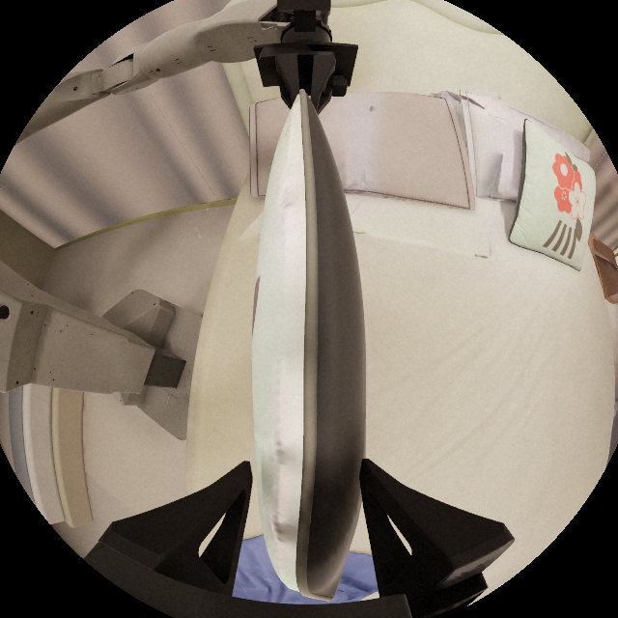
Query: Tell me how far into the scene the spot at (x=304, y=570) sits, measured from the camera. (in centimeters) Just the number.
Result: 6.0
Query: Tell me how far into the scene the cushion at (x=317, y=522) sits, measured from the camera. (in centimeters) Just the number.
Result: 7.1
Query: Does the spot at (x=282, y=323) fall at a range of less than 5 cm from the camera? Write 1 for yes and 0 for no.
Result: 0
